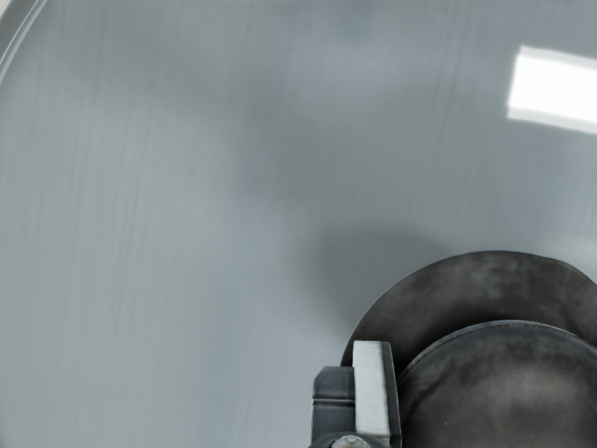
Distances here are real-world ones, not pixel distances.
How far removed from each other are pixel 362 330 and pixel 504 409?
0.034m

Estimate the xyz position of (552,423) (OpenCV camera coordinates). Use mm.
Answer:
(42, 33, 142)

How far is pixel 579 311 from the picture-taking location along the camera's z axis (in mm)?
161

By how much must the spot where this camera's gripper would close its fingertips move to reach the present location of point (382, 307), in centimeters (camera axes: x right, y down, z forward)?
(-2.2, -1.5, 0.0)

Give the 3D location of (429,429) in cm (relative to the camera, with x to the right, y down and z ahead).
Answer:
(2.2, 3.4, 14.5)

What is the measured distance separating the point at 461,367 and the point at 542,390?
0.013 m

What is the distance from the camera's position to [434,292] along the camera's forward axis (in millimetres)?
161

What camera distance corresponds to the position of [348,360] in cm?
16.8

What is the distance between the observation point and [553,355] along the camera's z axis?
0.142 m

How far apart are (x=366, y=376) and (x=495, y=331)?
2.3cm

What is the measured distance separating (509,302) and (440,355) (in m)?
0.021

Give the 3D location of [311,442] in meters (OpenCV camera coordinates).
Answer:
(0.002, 0.033, 0.129)

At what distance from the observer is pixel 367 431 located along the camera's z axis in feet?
0.413

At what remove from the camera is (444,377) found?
144 millimetres

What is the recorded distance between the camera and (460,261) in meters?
0.162

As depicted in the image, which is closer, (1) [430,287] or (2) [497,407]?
(2) [497,407]

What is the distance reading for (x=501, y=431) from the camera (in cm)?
14.2

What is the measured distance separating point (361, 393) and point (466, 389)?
0.018m

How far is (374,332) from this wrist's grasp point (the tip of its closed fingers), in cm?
2.6

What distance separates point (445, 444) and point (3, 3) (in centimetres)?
11.8

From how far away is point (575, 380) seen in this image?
0.142 metres
